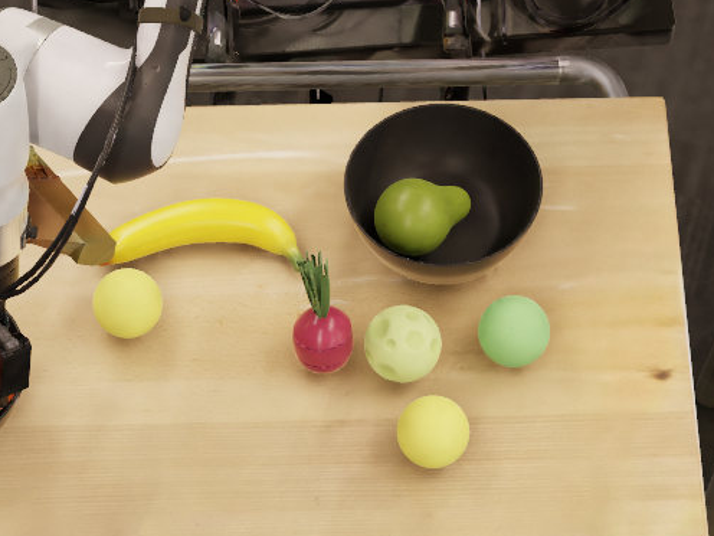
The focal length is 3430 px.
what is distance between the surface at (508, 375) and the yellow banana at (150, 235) 0.33 metres
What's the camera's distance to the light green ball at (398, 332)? 2.86 metres
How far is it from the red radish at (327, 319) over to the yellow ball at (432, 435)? 0.14 metres
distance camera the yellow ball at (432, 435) 2.82 metres
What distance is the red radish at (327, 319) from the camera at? 2.87 metres
